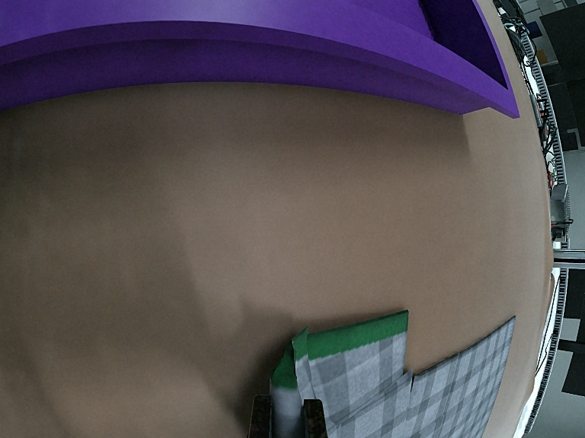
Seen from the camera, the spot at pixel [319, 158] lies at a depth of 142 mm.
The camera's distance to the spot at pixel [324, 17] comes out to 71 mm.
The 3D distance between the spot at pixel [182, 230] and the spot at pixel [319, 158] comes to 77 mm.
